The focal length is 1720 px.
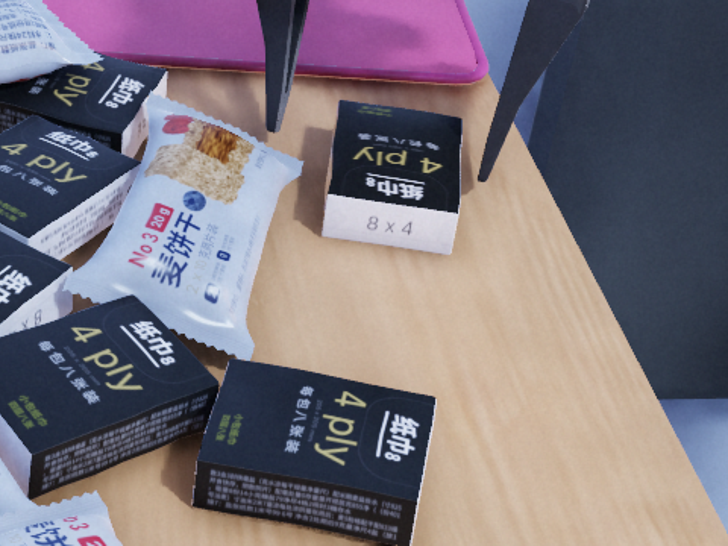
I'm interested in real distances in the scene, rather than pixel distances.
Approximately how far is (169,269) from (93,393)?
60 millimetres

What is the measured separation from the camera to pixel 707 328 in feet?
4.070

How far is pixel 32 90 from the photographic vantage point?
0.618 meters

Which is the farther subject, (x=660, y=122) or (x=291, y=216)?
(x=660, y=122)

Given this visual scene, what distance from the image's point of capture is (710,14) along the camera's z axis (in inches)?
42.40

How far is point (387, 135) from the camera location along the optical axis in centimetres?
62.7

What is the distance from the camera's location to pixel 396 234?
0.604m

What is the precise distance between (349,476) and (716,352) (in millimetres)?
823

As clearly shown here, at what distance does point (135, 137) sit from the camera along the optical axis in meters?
0.622

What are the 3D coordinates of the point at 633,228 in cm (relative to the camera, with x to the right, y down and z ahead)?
(18.4, -3.1, 117.0)

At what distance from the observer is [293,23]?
0.648m

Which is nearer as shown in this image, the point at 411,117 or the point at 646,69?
the point at 411,117

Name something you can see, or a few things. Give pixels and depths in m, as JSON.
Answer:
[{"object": "pale blue snack packet", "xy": [222, 213], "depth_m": 0.561}, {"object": "black tissue pack", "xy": [405, 161], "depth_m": 0.615}]

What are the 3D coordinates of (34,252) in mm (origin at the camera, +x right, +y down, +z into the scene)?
(-103, -6, 536)

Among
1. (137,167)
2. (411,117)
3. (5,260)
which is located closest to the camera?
(5,260)

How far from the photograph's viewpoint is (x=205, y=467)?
47.8cm

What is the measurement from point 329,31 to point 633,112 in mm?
430

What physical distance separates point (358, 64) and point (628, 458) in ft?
0.785
